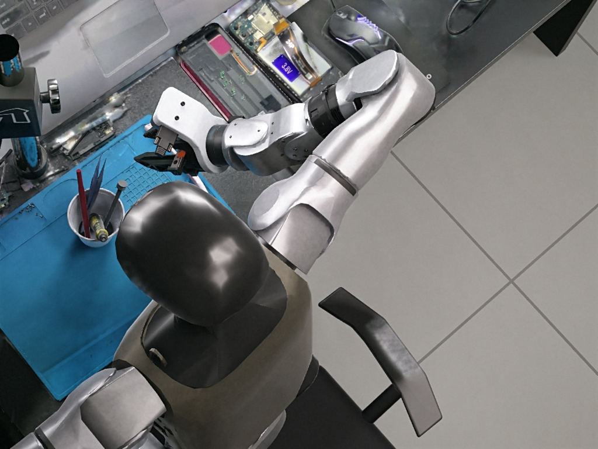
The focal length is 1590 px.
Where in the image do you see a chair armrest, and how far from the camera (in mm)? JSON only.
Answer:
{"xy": [389, 351], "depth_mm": 2286}

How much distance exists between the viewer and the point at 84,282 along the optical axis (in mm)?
2002

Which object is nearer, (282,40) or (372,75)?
(372,75)

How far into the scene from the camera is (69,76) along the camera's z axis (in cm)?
203.9

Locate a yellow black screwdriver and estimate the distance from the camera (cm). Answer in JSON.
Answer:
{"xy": [96, 225], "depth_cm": 195.5}

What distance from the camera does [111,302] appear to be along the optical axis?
1998 millimetres

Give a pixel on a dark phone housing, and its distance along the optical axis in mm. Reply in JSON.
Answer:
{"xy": [208, 47], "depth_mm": 2127}

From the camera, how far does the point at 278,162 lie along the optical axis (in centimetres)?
181.5

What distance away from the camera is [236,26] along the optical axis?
7.004 feet

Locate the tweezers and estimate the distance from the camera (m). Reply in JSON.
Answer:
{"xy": [92, 196], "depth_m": 1.960}

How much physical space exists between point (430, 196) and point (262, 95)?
0.815 metres

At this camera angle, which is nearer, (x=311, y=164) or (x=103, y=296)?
(x=311, y=164)

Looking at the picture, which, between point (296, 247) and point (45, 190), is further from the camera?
point (45, 190)

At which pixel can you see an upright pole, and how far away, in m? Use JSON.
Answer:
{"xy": [30, 163], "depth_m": 1.990}

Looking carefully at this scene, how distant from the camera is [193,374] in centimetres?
159.6

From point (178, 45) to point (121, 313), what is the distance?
14.78 inches

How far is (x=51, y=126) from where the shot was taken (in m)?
2.045

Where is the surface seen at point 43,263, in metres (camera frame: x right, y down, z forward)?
(-0.322, 0.049, 2.004)

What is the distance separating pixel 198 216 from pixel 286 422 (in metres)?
0.850

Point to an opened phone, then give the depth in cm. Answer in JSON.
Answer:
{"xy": [272, 27], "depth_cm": 214.2}

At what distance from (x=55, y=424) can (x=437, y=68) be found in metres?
0.828

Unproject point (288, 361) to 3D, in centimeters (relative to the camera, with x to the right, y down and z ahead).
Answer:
(-1.1, 14.7, 172.0)

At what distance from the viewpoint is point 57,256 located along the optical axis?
6.589ft
